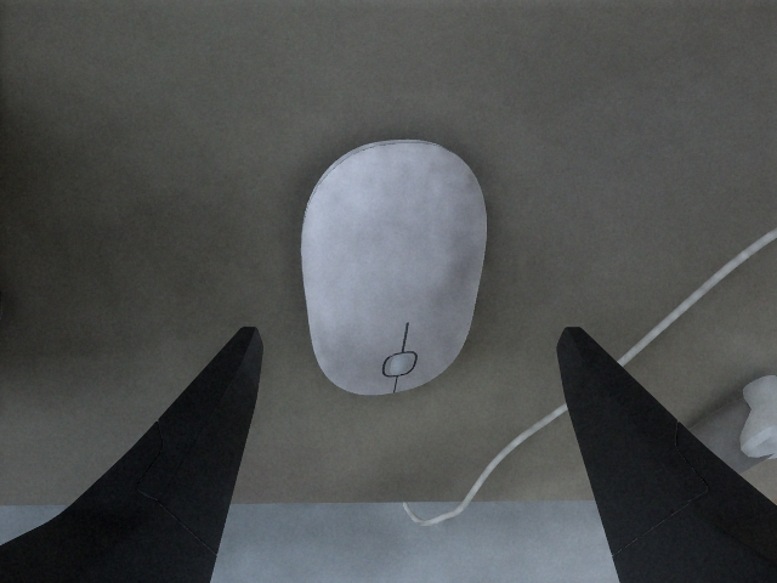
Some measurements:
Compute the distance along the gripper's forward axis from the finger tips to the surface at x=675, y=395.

0.06 m

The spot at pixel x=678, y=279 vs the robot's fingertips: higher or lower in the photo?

higher

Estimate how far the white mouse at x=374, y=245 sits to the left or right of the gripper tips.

0.01 m to the left

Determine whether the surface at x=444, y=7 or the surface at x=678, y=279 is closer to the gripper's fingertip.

the surface at x=444, y=7

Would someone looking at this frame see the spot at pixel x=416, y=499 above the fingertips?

no

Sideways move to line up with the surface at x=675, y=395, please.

0.17 m to the right

